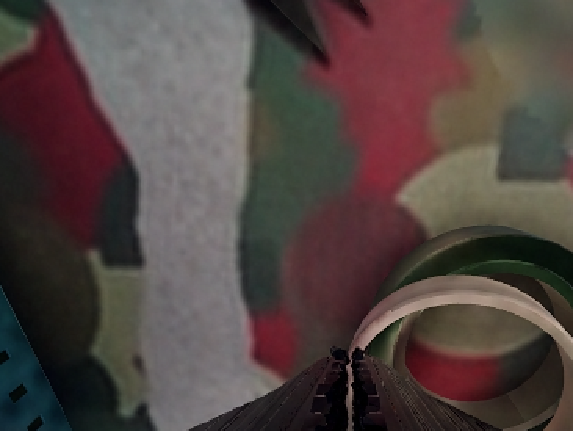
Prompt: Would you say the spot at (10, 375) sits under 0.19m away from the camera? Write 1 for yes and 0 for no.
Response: 1

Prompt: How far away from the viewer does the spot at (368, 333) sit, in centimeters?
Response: 6.4cm.

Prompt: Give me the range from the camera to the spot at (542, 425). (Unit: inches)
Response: 3.0in.

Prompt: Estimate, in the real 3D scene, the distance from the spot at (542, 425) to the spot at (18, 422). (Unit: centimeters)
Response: 13.4cm.

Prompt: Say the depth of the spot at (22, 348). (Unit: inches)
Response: 4.3in.

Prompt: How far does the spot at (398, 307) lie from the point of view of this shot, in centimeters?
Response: 6.2cm.

